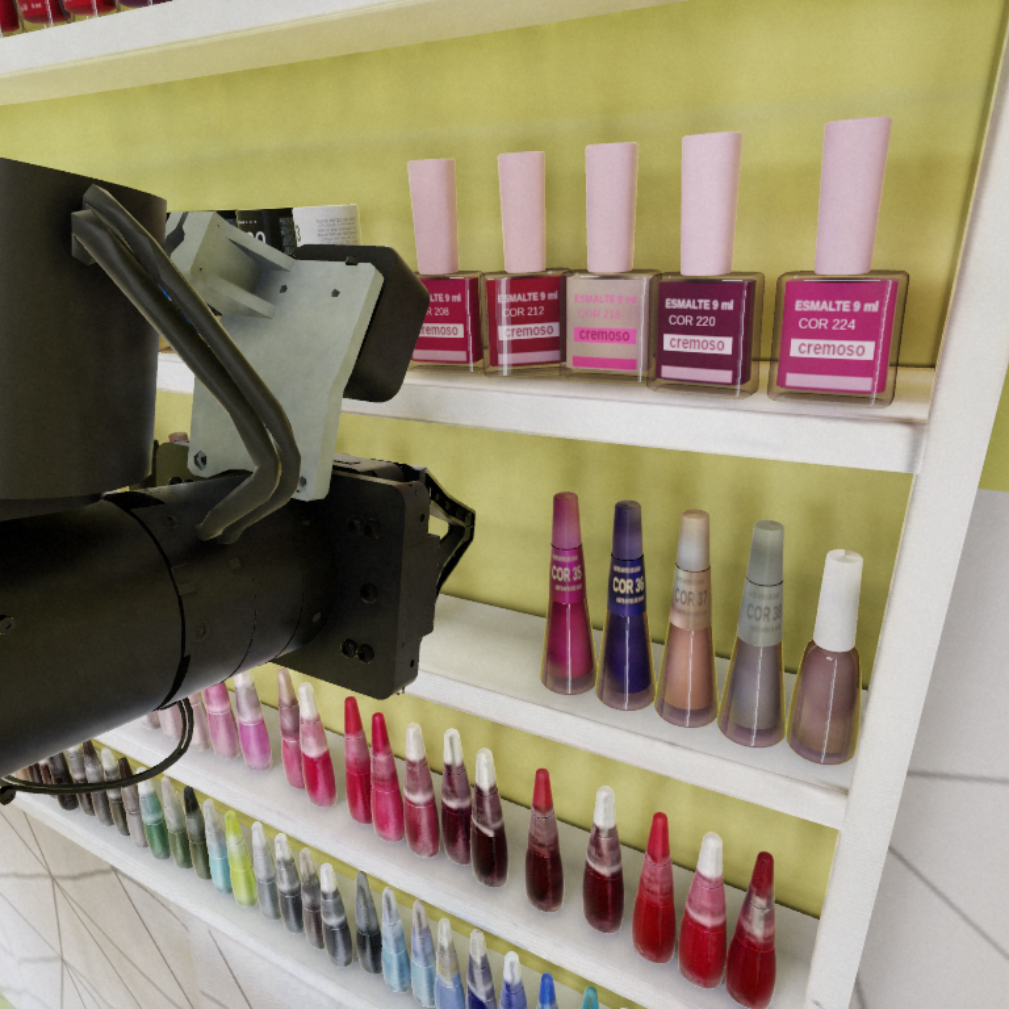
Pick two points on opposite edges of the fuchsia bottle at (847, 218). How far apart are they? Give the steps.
Physical span ≈ 8.1 cm
Opposite edges: (831, 405), (857, 118)
Span in the image = √((857 - 831)² + (405 - 118)²) = 288 px
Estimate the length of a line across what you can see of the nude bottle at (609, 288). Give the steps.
Physical span ≈ 8.1 cm
Opposite edges: (603, 382), (619, 143)
Span in the image = √((619 - 603)² + (382 - 143)²) = 240 px
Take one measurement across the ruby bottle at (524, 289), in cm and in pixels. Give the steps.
Physical span ≈ 8.1 cm
Opposite edges: (524, 152), (524, 377)
Span in the image = 377 - 152 = 225 px
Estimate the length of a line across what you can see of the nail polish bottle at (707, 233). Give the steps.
Physical span ≈ 8.1 cm
Opposite edges: (703, 396), (711, 132)
Span in the image = √((711 - 703)² + (396 - 132)²) = 264 px
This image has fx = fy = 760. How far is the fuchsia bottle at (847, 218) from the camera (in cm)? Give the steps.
Distance = focal length · physical span / span in the image = 760 · 8.1 / 288 = 21.4 cm
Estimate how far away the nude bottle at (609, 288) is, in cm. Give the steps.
Distance = focal length · physical span / span in the image = 760 · 8.1 / 240 = 25.6 cm
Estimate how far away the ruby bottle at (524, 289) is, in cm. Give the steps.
Distance = focal length · physical span / span in the image = 760 · 8.1 / 225 = 27.4 cm
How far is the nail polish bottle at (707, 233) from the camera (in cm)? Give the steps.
Distance = focal length · physical span / span in the image = 760 · 8.1 / 264 = 23.3 cm
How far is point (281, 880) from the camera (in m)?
0.539
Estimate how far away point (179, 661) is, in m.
0.180
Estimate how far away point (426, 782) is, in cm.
41.9
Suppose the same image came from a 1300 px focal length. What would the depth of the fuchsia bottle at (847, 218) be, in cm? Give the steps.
Distance = focal length · physical span / span in the image = 1300 · 8.1 / 288 = 36.6 cm
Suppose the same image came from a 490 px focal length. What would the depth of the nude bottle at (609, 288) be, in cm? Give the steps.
Distance = focal length · physical span / span in the image = 490 · 8.1 / 240 = 16.5 cm
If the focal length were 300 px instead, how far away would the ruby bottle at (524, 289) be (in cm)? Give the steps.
Distance = focal length · physical span / span in the image = 300 · 8.1 / 225 = 10.8 cm
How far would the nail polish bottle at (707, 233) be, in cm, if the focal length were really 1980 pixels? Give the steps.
Distance = focal length · physical span / span in the image = 1980 · 8.1 / 264 = 60.8 cm
